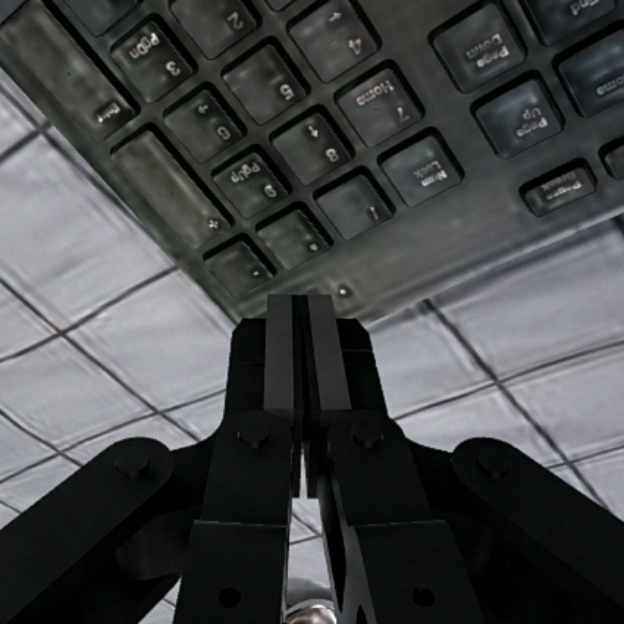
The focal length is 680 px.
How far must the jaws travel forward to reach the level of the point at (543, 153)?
36 mm along the approach axis.
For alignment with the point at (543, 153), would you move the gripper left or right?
That's right.
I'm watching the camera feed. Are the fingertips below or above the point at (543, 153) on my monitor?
In the picture, the fingertips are below the point at (543, 153).
